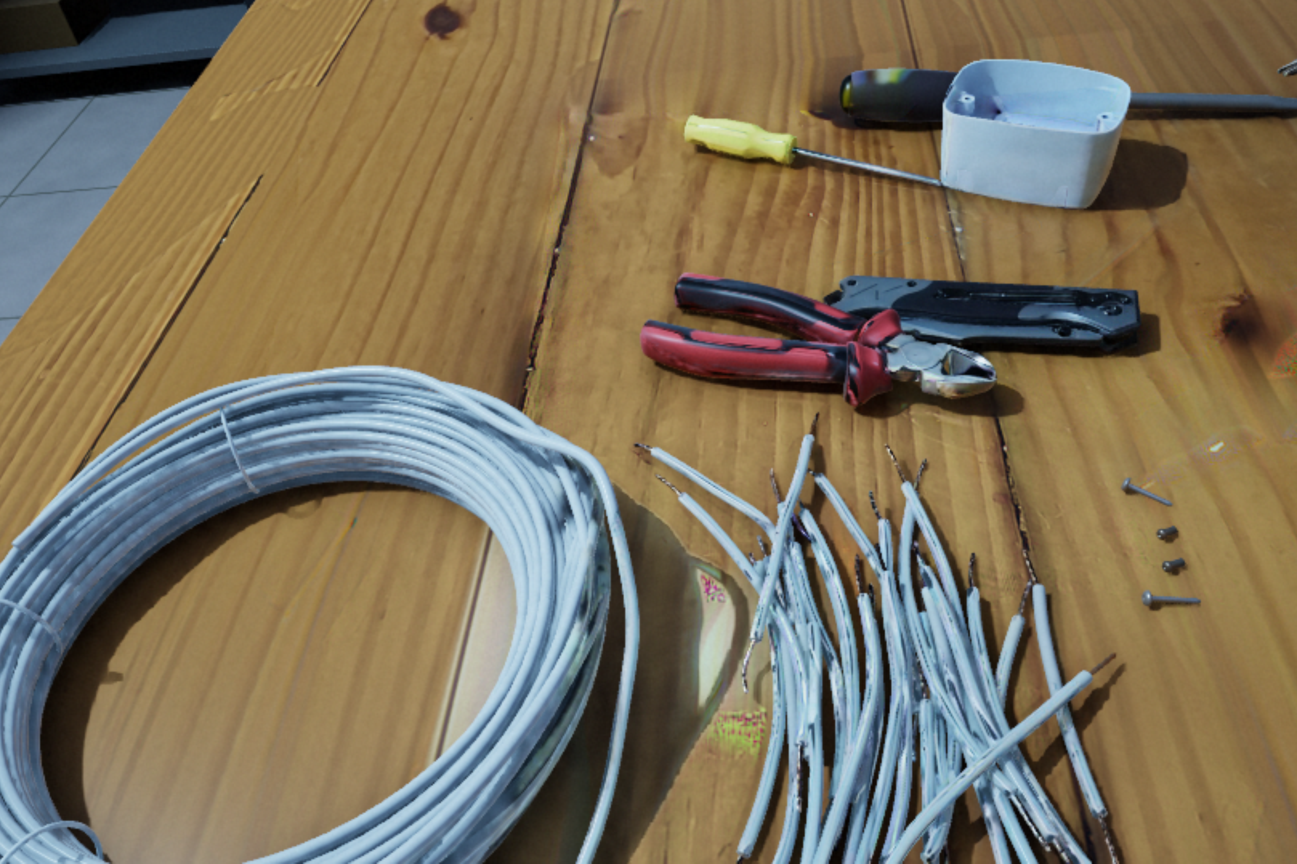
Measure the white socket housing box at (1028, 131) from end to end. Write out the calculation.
Physical span ≈ 8.4 cm
Endpoints: (942, 117), (1117, 146)
Apparent span = √((1117 − 942)² + (146 − 117)²) = 177 px
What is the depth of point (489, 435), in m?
0.45
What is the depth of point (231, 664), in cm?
42.4
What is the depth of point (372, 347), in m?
0.56
